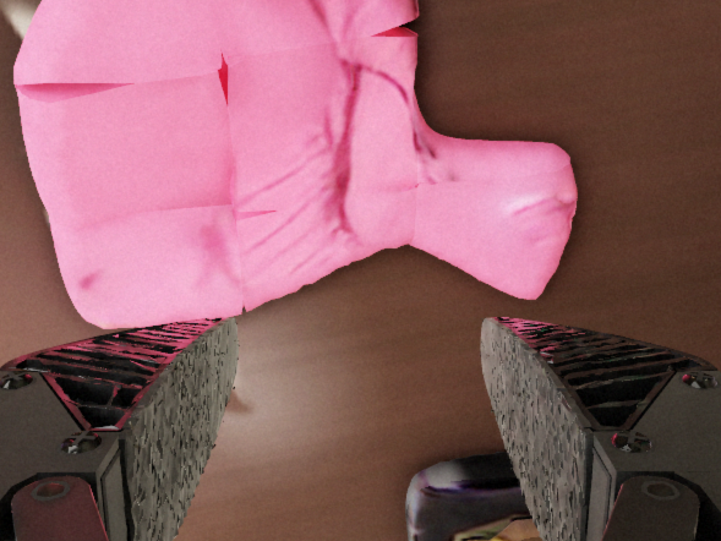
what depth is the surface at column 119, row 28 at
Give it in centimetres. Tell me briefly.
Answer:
That's 33.4 cm.
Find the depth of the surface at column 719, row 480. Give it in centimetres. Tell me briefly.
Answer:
Estimated at 9.0 cm.
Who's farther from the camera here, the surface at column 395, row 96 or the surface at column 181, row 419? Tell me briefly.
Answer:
That would be the surface at column 395, row 96.
